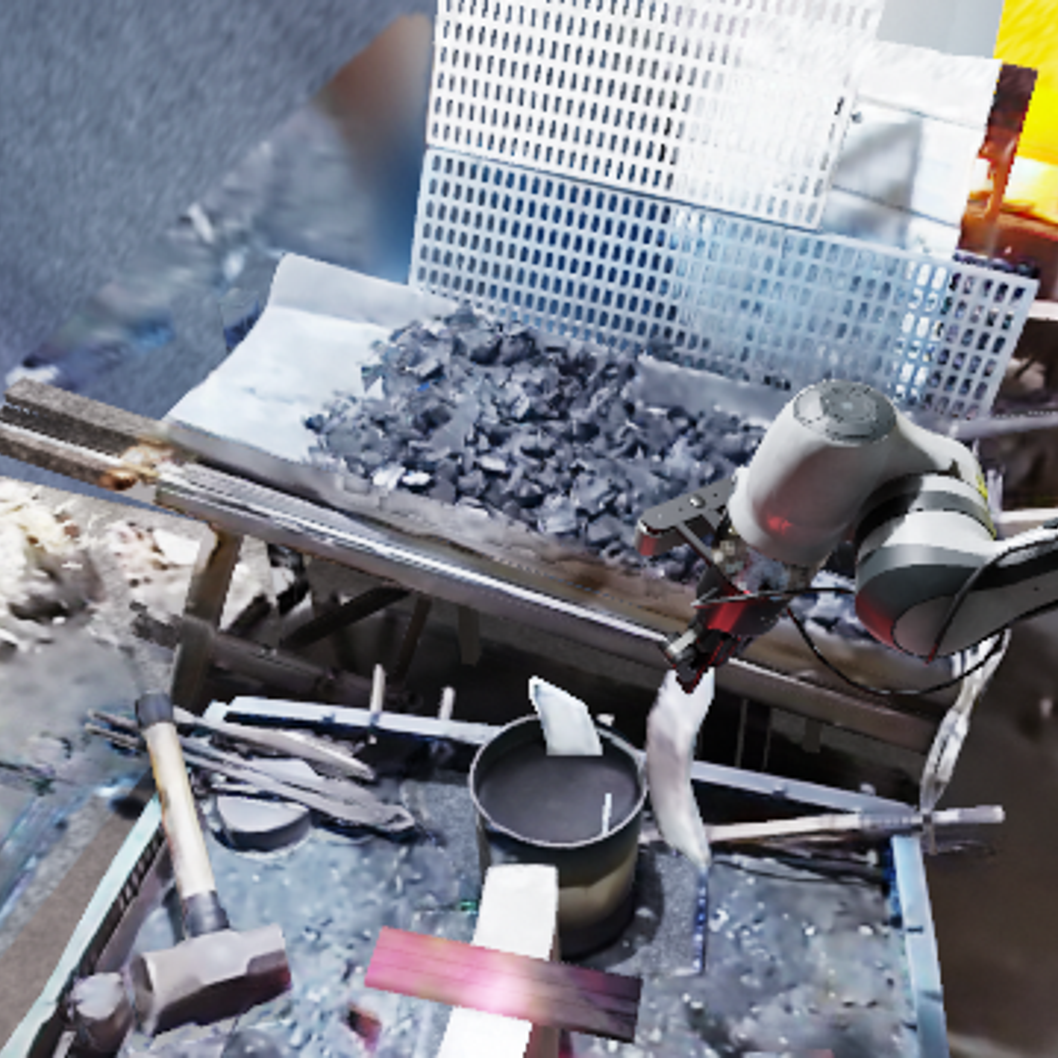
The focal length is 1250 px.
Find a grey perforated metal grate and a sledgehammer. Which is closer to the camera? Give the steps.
Grey perforated metal grate: pixel (894, 330), depth ~ 175.8 cm
Sledgehammer: pixel (230, 985), depth ~ 141.0 cm
Compare the depths: 141.0 < 175.8
Closer: sledgehammer
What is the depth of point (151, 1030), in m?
1.42
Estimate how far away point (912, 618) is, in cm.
87.2
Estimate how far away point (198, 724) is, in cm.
168.5
